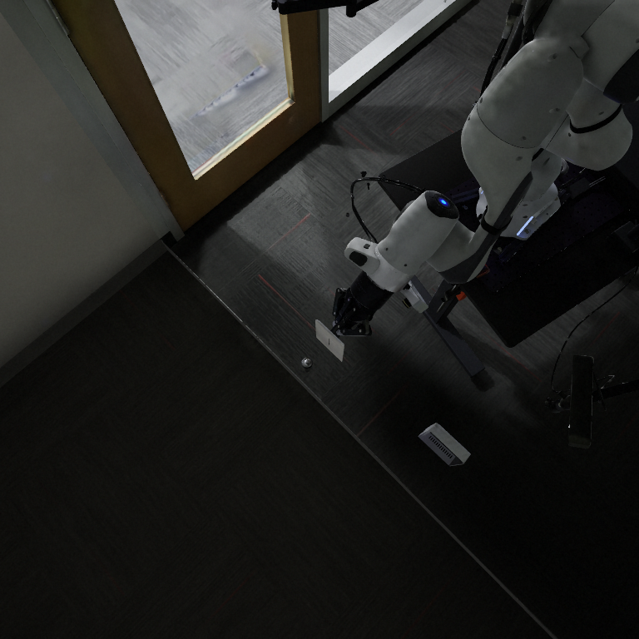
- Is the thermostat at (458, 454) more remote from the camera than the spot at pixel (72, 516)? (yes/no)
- No.
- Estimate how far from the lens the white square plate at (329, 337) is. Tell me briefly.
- Roughly 0.92 metres from the viewpoint.
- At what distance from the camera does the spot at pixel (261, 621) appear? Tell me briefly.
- 1.73 metres, roughly.
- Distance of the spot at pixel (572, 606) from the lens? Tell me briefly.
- I'd say 1.72 metres.
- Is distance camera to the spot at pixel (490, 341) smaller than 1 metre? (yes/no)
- No.
